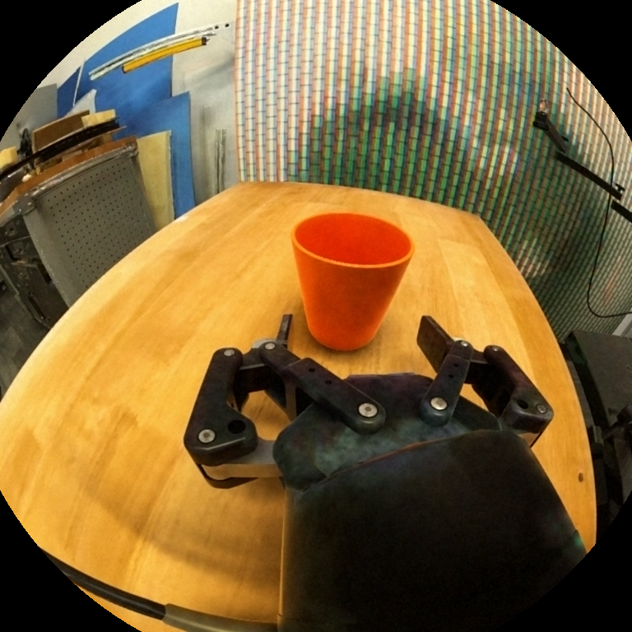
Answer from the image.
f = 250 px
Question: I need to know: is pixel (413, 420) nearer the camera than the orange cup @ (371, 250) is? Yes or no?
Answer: yes

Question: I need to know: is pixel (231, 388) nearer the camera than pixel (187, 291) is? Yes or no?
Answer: yes

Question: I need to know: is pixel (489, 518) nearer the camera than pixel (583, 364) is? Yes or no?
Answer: yes

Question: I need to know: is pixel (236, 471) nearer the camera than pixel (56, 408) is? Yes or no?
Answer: yes

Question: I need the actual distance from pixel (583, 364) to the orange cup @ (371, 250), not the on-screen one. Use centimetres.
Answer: 33.5 cm

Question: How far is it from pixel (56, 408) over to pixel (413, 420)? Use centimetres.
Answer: 27.3 cm

